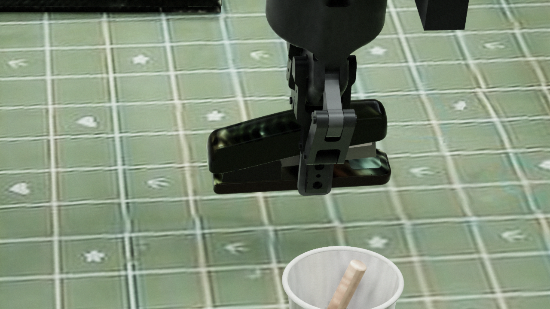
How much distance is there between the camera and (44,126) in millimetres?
1490

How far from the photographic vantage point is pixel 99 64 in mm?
1579

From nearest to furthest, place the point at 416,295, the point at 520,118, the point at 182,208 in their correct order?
the point at 416,295 < the point at 182,208 < the point at 520,118

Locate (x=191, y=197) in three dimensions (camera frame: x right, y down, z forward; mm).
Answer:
(-61, 31, 1405)

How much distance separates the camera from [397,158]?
145.9 centimetres

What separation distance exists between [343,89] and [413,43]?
43.8cm

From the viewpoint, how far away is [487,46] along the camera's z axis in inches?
63.78

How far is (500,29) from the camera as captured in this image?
1648 mm

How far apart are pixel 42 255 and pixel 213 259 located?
0.118 meters

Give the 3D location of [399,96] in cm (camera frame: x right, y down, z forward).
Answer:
(9.9, -4.6, 154.3)

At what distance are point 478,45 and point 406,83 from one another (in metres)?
0.094

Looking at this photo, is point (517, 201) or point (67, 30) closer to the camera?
point (517, 201)

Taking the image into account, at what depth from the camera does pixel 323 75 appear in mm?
1186

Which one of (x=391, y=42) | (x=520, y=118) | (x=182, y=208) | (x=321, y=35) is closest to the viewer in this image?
(x=321, y=35)

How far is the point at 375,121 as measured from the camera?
1.252 meters

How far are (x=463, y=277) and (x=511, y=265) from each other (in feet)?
0.122

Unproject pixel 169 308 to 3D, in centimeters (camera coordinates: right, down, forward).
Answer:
(-7.0, 10.2, 128.5)

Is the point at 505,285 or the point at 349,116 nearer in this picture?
the point at 349,116

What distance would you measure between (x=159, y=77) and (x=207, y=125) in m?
0.087

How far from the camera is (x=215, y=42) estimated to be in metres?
1.617

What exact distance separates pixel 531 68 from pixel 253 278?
38.6 centimetres

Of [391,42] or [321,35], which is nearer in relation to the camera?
[321,35]

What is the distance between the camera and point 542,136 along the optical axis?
149.3 cm
